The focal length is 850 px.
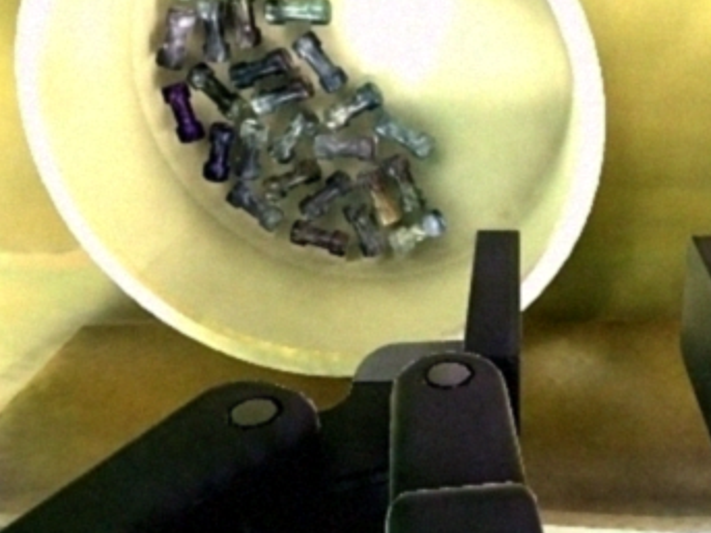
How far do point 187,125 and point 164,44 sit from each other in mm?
21

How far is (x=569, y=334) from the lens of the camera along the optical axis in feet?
0.748

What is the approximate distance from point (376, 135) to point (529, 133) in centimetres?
4.0

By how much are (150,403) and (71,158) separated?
66mm

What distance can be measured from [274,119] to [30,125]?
2.26 inches

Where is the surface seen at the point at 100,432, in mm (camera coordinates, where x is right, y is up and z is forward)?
(-59, -38, 222)

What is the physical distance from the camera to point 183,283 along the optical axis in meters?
0.213

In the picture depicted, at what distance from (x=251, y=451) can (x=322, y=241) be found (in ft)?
0.497

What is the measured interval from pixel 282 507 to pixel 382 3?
0.484 ft

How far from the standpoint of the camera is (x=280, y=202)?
235 millimetres

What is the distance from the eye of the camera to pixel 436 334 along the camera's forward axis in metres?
0.196

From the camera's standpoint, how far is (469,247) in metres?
0.225

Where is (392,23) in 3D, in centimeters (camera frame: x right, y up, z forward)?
(0.9, 6.0, 20.5)

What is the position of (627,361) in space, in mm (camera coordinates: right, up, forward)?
(70, -25, 212)

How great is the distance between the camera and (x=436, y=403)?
8.4cm

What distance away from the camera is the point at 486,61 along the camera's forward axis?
20.3cm

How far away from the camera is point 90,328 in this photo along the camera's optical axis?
0.887ft

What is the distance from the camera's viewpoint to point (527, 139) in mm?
210
